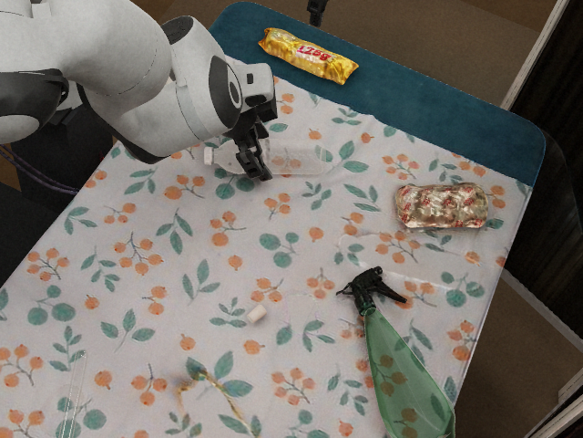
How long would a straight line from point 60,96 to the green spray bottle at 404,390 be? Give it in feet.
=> 2.1 feet
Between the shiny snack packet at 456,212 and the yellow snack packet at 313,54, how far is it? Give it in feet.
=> 1.4 feet
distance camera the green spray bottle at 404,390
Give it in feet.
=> 3.9 feet
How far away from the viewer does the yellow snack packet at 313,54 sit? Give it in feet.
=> 5.3 feet
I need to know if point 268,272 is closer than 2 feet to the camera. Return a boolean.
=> False
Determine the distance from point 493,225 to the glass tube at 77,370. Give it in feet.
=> 2.5 feet
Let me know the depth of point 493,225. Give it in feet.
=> 4.9 feet
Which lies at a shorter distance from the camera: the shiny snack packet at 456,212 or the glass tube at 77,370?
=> The glass tube
